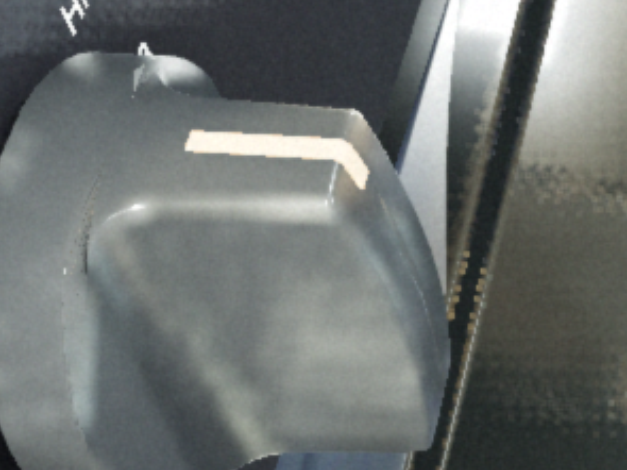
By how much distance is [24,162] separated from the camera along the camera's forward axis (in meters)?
0.177

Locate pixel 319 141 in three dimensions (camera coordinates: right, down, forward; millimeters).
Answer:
(1, -9, 169)

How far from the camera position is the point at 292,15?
257 millimetres

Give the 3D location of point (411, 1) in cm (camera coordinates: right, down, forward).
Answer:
(1.8, -4.2, 31.1)

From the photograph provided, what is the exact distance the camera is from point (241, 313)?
0.183 metres

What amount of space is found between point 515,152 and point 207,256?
334 millimetres

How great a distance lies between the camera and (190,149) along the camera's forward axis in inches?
6.79

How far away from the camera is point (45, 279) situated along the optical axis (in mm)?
172

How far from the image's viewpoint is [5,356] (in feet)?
0.573

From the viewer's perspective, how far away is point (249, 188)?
169 millimetres

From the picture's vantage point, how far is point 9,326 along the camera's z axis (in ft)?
0.570

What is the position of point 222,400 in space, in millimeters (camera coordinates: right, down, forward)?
(-11, 19, 196)

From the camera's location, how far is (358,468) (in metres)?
0.422
